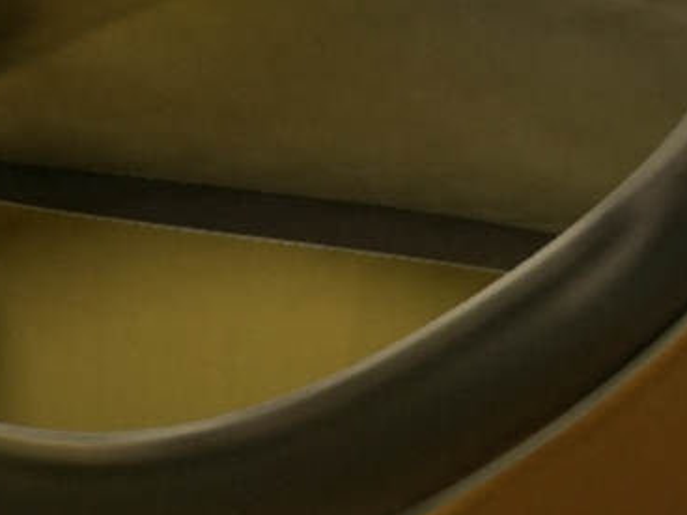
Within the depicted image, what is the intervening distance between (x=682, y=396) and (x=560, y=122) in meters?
0.064

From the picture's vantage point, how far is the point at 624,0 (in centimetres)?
41.2

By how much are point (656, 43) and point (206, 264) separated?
65mm

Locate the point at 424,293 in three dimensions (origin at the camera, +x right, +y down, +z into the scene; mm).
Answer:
(8, 4, 462)

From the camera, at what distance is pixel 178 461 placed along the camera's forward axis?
387 mm

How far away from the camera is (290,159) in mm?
470

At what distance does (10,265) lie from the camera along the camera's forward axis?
469 mm

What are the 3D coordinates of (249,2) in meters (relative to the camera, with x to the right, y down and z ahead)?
(-0.009, -0.026, 0.453)

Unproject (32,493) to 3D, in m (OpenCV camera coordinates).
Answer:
(-0.027, 0.020, 0.386)

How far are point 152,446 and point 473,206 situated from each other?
9.0cm

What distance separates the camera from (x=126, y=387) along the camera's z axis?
45.9cm

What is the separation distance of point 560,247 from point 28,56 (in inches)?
3.96

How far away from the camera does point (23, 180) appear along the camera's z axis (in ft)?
1.571

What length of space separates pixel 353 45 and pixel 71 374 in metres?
0.044

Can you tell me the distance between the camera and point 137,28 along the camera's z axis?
461 millimetres

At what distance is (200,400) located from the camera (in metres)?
0.458

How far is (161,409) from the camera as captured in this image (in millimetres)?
457

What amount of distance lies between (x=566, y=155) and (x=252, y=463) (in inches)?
3.19
